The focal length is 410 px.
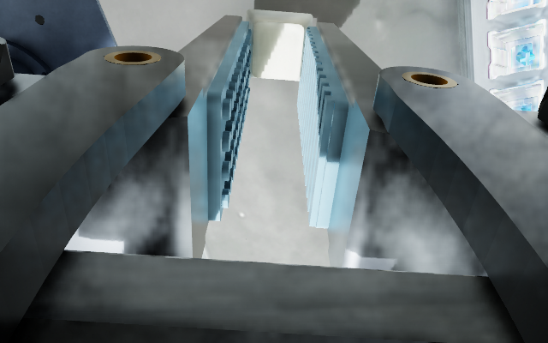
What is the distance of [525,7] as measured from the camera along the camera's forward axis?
120 mm

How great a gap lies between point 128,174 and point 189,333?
30 mm

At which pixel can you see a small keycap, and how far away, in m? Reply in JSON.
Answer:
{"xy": [284, 51], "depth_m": 0.105}

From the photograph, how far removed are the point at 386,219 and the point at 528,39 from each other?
10.6cm

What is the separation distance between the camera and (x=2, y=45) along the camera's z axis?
0.046m

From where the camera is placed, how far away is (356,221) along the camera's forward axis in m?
0.050

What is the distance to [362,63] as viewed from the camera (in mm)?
73

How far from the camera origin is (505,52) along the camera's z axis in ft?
0.409

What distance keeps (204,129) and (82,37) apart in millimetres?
600

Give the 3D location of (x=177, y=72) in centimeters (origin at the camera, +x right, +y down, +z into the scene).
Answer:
(-1.0, -1.0, 4.3)

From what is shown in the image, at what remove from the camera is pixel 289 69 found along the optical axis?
108 millimetres

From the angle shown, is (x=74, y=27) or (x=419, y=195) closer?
(x=419, y=195)

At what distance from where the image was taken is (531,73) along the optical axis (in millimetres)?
132

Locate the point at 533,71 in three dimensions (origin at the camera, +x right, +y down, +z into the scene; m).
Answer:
(0.084, -0.032, 0.132)

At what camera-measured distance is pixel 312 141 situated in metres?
0.070

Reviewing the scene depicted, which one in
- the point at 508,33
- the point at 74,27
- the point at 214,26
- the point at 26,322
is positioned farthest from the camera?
the point at 74,27

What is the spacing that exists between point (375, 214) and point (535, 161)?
2.1 centimetres

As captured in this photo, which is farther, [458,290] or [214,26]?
[214,26]
